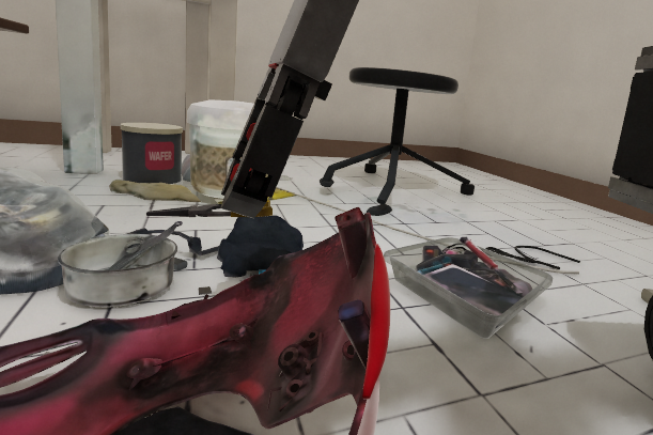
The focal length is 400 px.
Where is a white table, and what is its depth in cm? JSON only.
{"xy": [208, 21], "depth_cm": 164.6}
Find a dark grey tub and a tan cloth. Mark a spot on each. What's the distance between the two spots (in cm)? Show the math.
Dark grey tub: at (144, 155), depth ≈ 114.9 cm
Tan cloth: at (179, 195), depth ≈ 105.2 cm
Gap across the image ≈ 18.4 cm
Depth gap = 114.9 − 105.2 = 9.7 cm
Straight-line distance = √(gap across the image² + depth gap²) = √(18.4² + 9.7²) = 20.8 cm
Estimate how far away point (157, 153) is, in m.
1.162
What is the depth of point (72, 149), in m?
1.188
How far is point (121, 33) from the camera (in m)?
1.622
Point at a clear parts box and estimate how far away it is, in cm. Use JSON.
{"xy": [440, 296], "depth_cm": 59.7}
